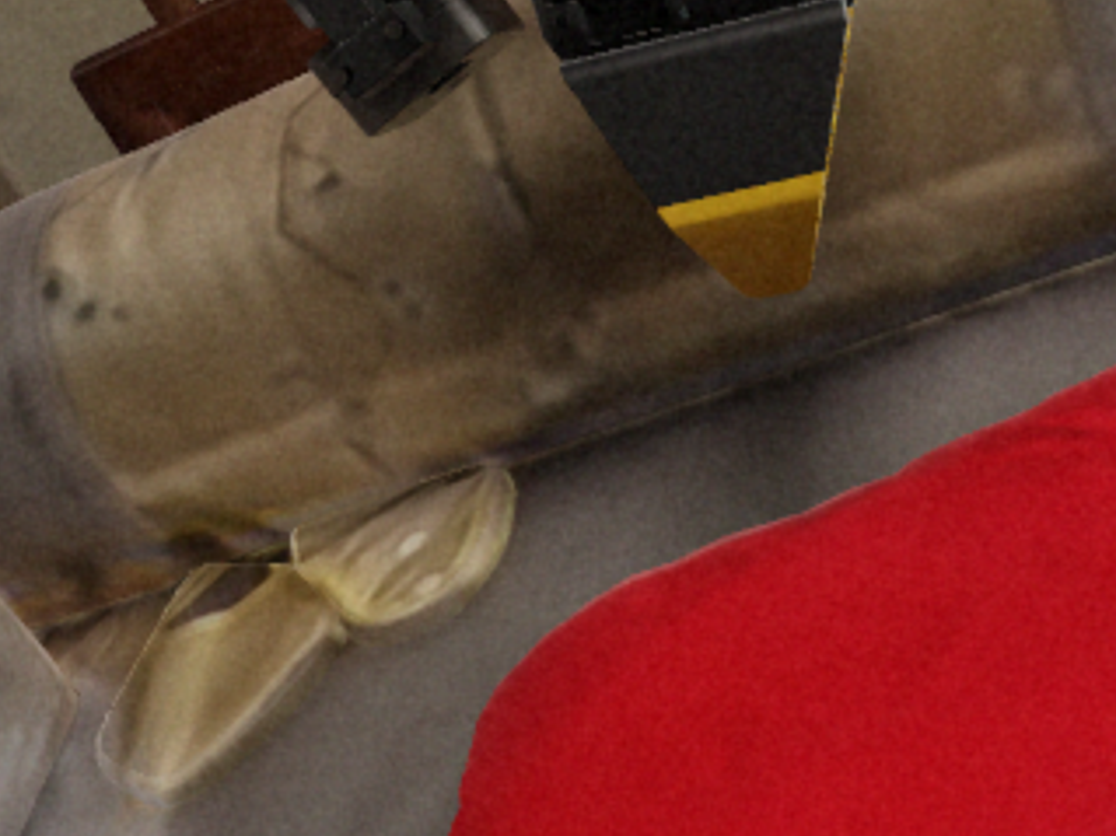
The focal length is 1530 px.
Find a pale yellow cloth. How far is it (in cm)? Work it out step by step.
Pixel: (348, 571)
Opposite edges: (98, 751), (503, 468)
Span in the image = √((503 − 98)² + (751 − 468)²) = 494 px
True span ≈ 14.9 cm
Distance = focal length × true span / span in the image = 1530 × 14.9 / 494 = 46.1 cm
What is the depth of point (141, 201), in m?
0.524
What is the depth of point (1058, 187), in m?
0.444
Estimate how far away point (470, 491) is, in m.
0.511
